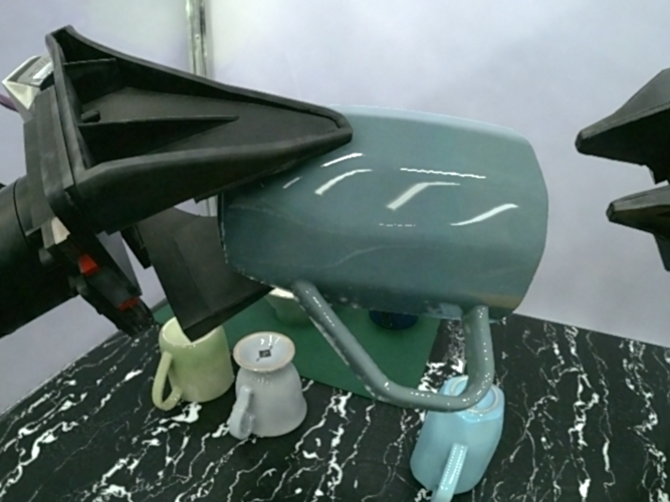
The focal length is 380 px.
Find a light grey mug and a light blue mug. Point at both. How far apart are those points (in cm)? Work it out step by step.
Light grey mug: at (262, 401), depth ≈ 38.9 cm
Light blue mug: at (460, 452), depth ≈ 28.3 cm
Gap in the image plane ≈ 18.0 cm
Depth gap = 38.9 - 28.3 = 10.6 cm
Straight-line distance = √(gap in the image plane² + depth gap²) = √(18.0² + 10.6²) = 20.9 cm
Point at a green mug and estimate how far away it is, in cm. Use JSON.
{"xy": [195, 378], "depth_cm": 43.6}
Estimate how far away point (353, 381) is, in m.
0.482
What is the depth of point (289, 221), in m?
0.114
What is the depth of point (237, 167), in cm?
9.4
